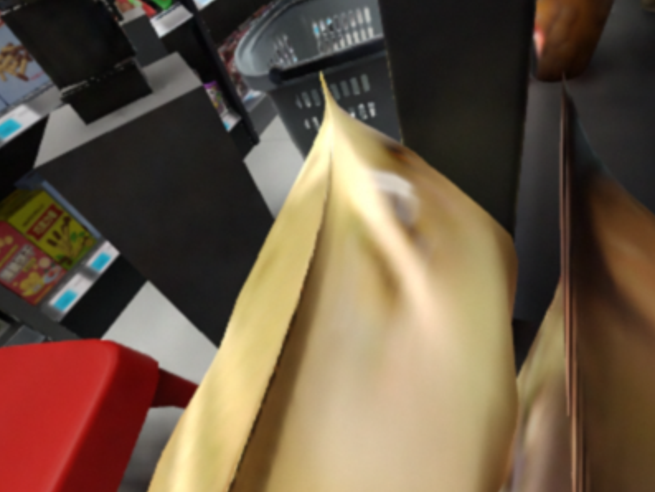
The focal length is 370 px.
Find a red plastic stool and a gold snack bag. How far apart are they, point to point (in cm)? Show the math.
Red plastic stool: pixel (10, 454), depth ≈ 36.5 cm
Gold snack bag: pixel (284, 487), depth ≈ 4.4 cm
Difference in the image plane ≈ 34.8 cm
Depth difference = 36.5 - 4.4 = 32.1 cm
Straight-line distance = sqrt(difference in the image plane^2 + depth difference^2) = sqrt(34.8^2 + 32.1^2) = 47.3 cm
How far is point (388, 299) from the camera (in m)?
0.05
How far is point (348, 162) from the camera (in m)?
0.07
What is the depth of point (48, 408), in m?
0.39
